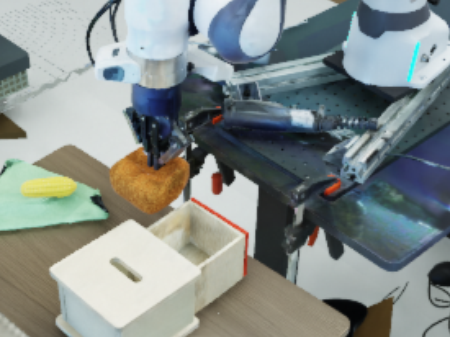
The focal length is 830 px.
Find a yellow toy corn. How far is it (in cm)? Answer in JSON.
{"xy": [48, 187], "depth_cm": 138.4}
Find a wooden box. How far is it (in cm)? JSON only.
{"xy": [115, 296], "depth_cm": 109.2}
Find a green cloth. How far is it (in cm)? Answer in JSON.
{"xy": [5, 192], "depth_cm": 143.1}
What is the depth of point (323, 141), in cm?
144.3
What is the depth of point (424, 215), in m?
1.307
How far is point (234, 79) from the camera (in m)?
1.543
